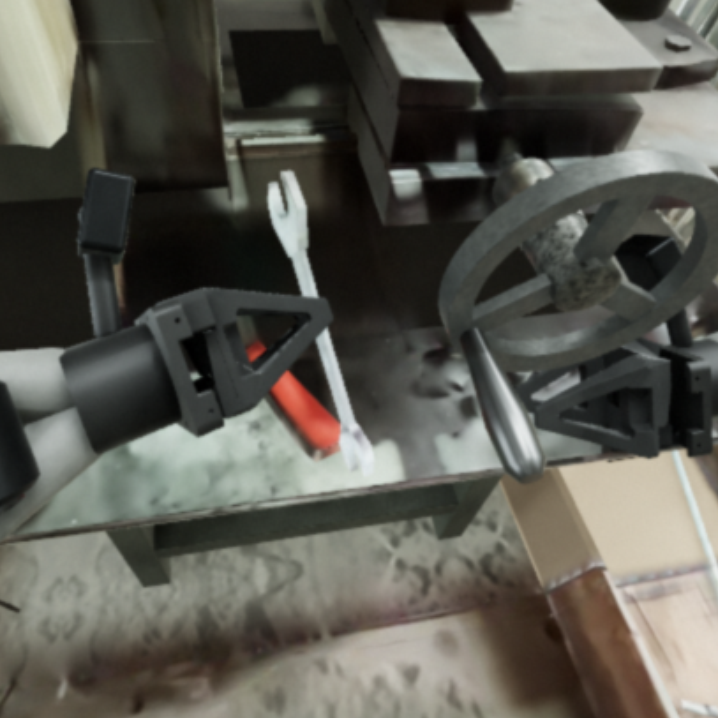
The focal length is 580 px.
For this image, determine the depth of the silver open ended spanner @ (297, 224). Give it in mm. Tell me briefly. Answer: Measured from the camera, the silver open ended spanner @ (297, 224) is 323 mm away.
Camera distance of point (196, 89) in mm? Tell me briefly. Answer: Point (196, 89) lies at roughly 298 mm from the camera.
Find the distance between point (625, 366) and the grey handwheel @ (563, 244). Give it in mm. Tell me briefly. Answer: The direct distance between point (625, 366) and the grey handwheel @ (563, 244) works out to 153 mm.
